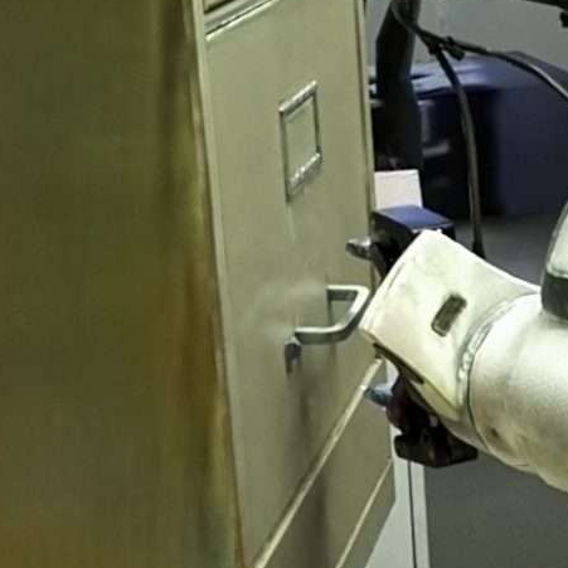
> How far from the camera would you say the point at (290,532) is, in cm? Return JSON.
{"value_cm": 97.7}
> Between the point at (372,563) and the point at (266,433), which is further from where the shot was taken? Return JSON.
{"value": "point at (372,563)"}
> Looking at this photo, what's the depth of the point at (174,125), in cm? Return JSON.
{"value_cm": 81.7}
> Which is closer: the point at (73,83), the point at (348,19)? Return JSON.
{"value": "point at (73,83)"}
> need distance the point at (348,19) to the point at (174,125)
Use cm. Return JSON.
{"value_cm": 34.5}
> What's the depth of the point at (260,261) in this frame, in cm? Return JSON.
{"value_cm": 92.0}
